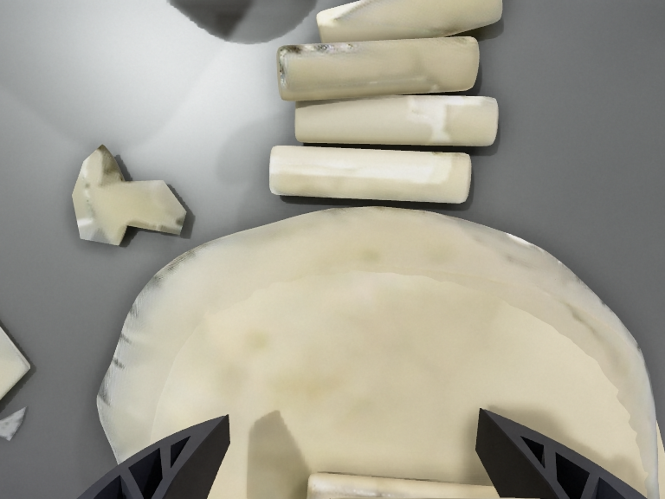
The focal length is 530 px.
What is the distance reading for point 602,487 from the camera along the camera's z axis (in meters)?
0.130

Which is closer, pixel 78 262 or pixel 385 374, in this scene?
pixel 385 374

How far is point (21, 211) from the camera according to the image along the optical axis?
0.233 meters

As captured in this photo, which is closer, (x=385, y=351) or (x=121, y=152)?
(x=385, y=351)

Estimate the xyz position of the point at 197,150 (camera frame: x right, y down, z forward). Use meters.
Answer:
(-0.059, -0.043, 0.229)

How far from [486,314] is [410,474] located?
0.227 feet

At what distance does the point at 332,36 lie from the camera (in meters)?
0.207

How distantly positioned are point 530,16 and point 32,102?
21.5 cm

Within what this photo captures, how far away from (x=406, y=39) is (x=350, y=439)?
0.157 metres

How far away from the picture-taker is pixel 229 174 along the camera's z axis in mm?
230

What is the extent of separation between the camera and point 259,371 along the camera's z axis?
20.3cm

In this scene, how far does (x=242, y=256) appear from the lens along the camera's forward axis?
0.679ft

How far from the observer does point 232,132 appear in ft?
0.748

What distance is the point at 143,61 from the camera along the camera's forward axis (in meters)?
0.225

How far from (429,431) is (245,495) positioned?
0.250 ft

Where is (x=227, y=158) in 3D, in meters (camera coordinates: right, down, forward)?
(-0.046, -0.039, 0.229)

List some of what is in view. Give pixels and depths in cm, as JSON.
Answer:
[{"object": "cream angular scrap", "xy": [122, 204], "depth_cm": 22.1}, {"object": "cream cylinder", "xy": [365, 67], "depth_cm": 20.0}]
